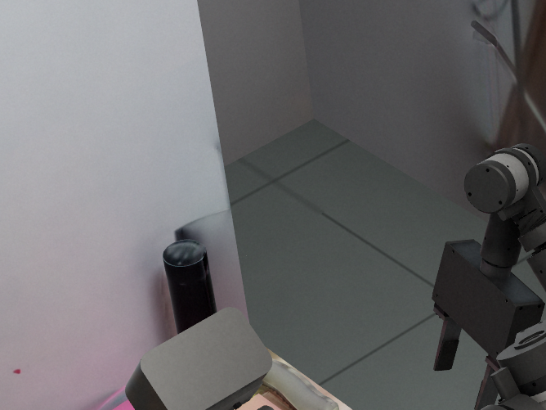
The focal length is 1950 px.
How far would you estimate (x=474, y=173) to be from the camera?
7.355 ft

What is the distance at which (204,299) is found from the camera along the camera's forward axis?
2554 mm

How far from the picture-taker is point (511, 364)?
1.952 meters

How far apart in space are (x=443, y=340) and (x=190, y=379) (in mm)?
838

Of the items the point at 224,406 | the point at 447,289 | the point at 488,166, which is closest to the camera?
the point at 224,406

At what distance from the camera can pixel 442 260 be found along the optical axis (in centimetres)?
242.8

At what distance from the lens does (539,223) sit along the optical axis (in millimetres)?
2265

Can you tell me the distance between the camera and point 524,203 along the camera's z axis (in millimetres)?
2269

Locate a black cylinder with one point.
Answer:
[189,313]

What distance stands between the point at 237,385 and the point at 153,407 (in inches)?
2.95

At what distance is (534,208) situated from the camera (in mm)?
2266

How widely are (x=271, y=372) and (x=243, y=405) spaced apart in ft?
0.203

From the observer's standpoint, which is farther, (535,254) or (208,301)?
(208,301)

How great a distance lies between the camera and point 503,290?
91.86 inches

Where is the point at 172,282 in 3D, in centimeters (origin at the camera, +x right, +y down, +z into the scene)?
(-13.2, 10.1, 253.9)

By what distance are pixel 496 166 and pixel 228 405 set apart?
65.1 centimetres

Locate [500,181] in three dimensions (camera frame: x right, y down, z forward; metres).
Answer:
(0.260, -0.027, 2.225)

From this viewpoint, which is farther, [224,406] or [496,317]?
[496,317]
